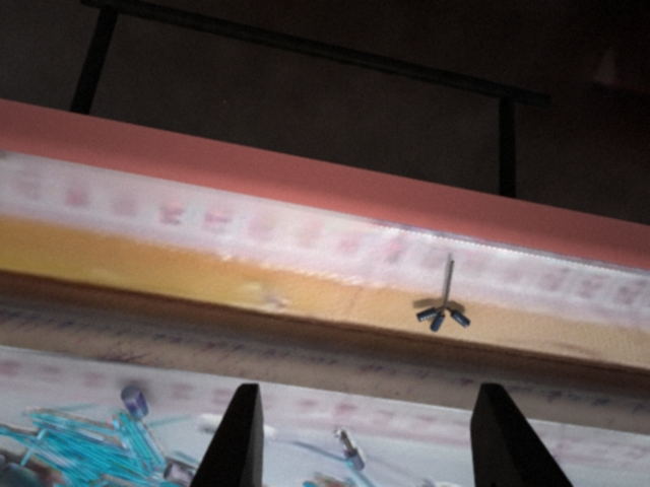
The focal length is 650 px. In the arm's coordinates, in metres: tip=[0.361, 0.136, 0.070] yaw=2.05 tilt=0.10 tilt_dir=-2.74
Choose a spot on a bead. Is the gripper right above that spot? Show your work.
Bead: at (134, 399)
Where the gripper would land: (356, 236)
Error right in the image ~ -0.052 m
Error up in the image ~ -0.034 m
Image right, in the arm's axes = (cos(yaw), sin(yaw)) = (cos(2.05), sin(2.05)) = (-0.461, 0.887)
Image up, in the arm's axes = (-sin(yaw), cos(yaw)) = (-0.887, -0.461)
Move = error right * image right + error up * image up = -0.052 * (-0.461, 0.887) + (-0.034) * (-0.887, -0.461) = (0.054, -0.030) m
New position = tip + move = (0.361, 0.136) + (0.054, -0.030) = (0.415, 0.106) m
Length of the move = sqrt(0.054**2 + (-0.030)**2) = 0.062 m
Lined up (within 0.02 m)? 0.062 >= 0.02, so no
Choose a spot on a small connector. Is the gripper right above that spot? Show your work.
Small connector: at (358, 463)
Where the gripper would land: (356, 236)
Error right in the image ~ 0.002 m
Error up in the image ~ -0.063 m
Image right, in the arm's axes = (cos(yaw), sin(yaw)) = (cos(2.05), sin(2.05)) = (-0.461, 0.887)
Image up, in the arm's axes = (-sin(yaw), cos(yaw)) = (-0.887, -0.461)
Move = error right * image right + error up * image up = 0.002 * (-0.461, 0.887) + (-0.063) * (-0.887, -0.461) = (0.055, 0.031) m
New position = tip + move = (0.361, 0.136) + (0.055, 0.031) = (0.416, 0.167) m
Length of the move = sqrt(0.055**2 + 0.031**2) = 0.063 m
Lined up (within 0.02 m)? 0.063 >= 0.02, so no
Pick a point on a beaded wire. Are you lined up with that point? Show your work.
Beaded wire: at (464, 324)
Where the gripper would land: (356, 236)
Error right in the image ~ 0.028 m
Error up in the image ~ -0.025 m
Image right, in the arm's axes = (cos(yaw), sin(yaw)) = (cos(2.05), sin(2.05)) = (-0.461, 0.887)
Image up, in the arm's axes = (-sin(yaw), cos(yaw)) = (-0.887, -0.461)
Move = error right * image right + error up * image up = 0.028 * (-0.461, 0.887) + (-0.025) * (-0.887, -0.461) = (0.009, 0.036) m
New position = tip + move = (0.361, 0.136) + (0.009, 0.036) = (0.370, 0.172) m
Length of the move = sqrt(0.009**2 + 0.036**2) = 0.037 m
Lined up (within 0.02 m)? 0.037 >= 0.02, so no
